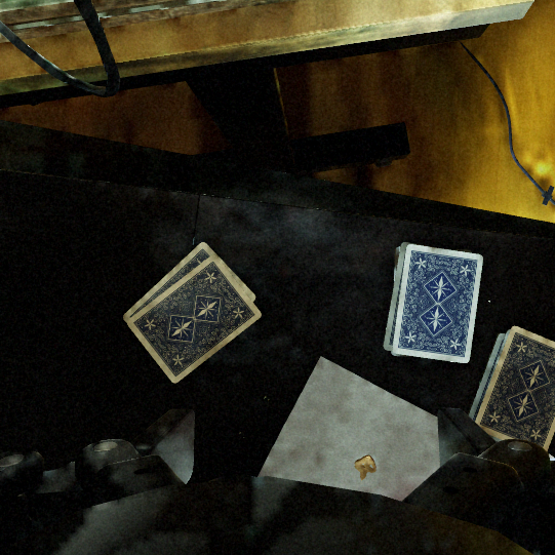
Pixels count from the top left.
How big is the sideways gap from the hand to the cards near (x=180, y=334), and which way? Left 115 mm
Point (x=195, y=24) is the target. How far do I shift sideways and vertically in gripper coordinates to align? Left 109 mm, up 268 mm
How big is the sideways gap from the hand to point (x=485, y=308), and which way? Right 134 mm
